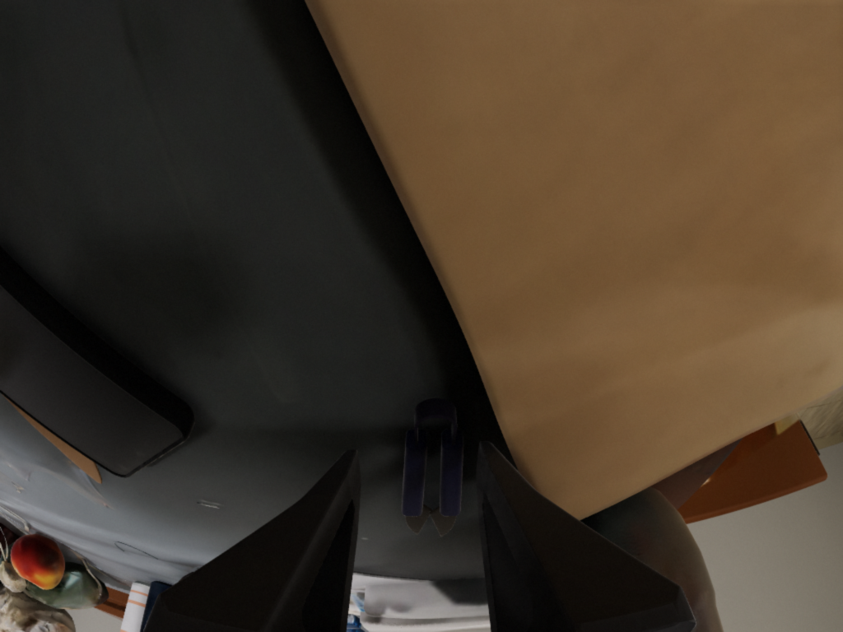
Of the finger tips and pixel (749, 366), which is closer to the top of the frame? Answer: pixel (749, 366)
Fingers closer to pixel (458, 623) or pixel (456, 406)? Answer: pixel (456, 406)
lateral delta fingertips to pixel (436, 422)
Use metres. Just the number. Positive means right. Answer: 0.006
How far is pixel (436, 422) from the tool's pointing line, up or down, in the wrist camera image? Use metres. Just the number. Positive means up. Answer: 0.003
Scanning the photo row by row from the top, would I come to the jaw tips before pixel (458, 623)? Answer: yes
